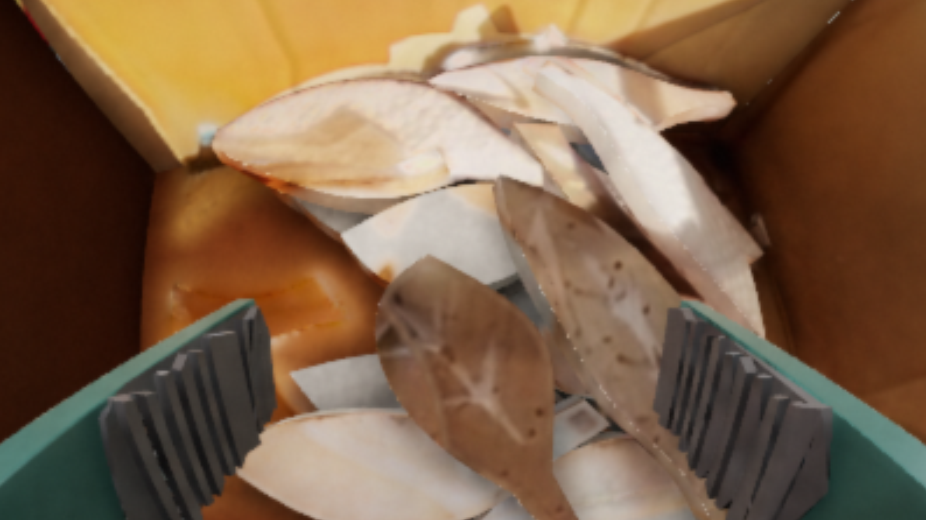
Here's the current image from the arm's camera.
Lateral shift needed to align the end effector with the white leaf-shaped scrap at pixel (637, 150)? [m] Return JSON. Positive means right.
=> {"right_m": 0.053}
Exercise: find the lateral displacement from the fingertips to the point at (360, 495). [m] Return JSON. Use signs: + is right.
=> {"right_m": -0.030}
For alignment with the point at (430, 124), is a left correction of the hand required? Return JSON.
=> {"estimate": true}
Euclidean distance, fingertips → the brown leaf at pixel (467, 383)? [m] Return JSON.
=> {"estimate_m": 0.024}
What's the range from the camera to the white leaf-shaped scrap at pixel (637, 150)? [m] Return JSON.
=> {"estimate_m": 0.125}
